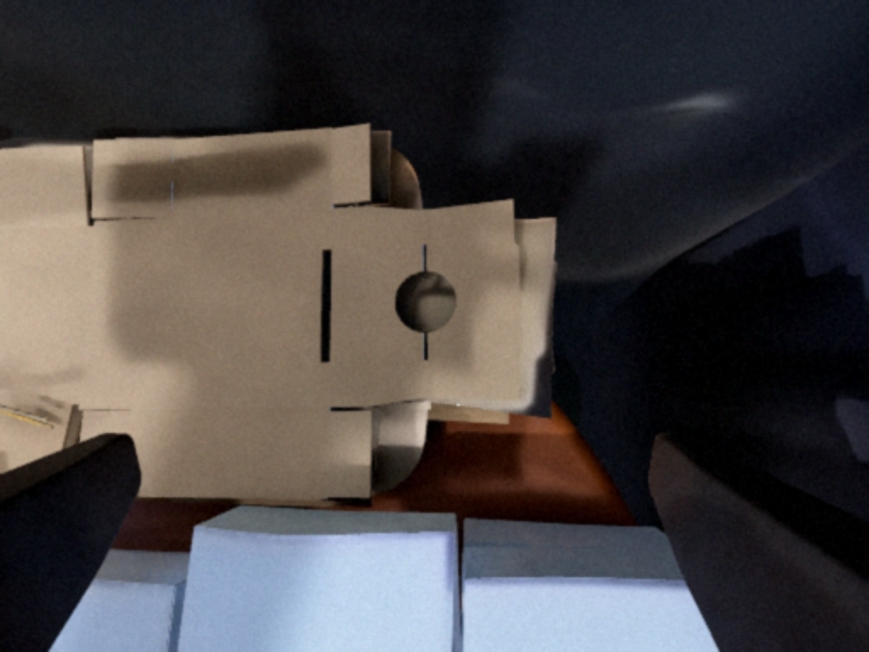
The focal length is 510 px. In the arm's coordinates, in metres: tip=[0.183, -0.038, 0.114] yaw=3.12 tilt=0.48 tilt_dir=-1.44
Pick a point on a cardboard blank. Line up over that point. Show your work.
Cardboard blank: at (238, 379)
Where the gripper would land: (440, 421)
Error right in the picture ~ -0.070 m
Error up in the picture ~ 0.015 m
Picture right, in the arm's axes = (cos(yaw), sin(yaw)) = (cos(3.12), sin(3.12)) = (-1.000, 0.022)
Picture up, in the arm's axes = (-sin(yaw), cos(yaw)) = (-0.022, -1.000)
Move = error right * picture right + error up * picture up = -0.070 * (-1.000, 0.022) + 0.015 * (-0.022, -1.000) = (0.070, -0.017) m
Goal = tip + move = (0.183, -0.038) + (0.070, -0.017) = (0.253, -0.055) m
Distance to move = sqrt(0.070**2 + (-0.017)**2) = 0.072 m
Already lined up (within 0.02 m)? 0.072 >= 0.02, so no
